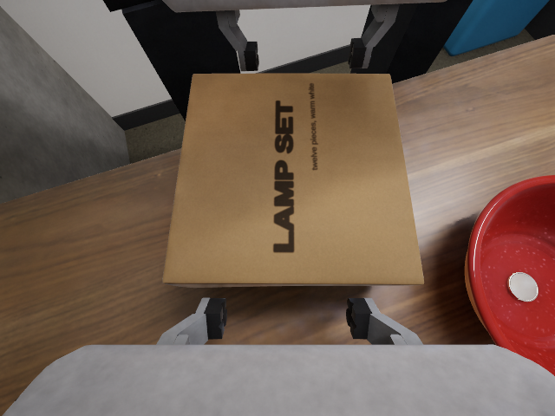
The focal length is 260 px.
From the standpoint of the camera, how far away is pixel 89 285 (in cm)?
23.5

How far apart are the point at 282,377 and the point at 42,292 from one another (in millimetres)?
254

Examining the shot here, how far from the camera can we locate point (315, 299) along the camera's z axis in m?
0.23

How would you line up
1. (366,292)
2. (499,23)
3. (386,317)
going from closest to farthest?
1. (386,317)
2. (366,292)
3. (499,23)

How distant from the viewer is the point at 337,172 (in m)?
0.17

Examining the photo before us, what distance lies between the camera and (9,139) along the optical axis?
630mm

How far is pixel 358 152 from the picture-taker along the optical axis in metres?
0.17

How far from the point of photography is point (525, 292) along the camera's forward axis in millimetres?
220

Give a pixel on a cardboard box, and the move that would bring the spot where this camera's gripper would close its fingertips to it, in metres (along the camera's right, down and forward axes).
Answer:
[337, 168], offset (0.033, -0.089, 0.002)

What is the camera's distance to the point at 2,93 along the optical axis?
0.66 metres

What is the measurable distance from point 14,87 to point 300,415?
1022 millimetres

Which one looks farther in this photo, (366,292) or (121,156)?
(121,156)

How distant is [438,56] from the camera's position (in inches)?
55.39

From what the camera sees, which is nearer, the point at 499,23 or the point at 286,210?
the point at 286,210

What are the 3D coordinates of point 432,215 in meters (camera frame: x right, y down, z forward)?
(0.148, 0.007, 0.247)

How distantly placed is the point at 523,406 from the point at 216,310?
13.4cm

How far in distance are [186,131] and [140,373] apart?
0.14 meters

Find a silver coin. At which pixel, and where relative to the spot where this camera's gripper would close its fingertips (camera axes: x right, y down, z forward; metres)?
(522,282), offset (0.204, 0.001, 0.055)

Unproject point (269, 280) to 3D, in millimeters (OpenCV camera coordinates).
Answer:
(-5, 41, 148)
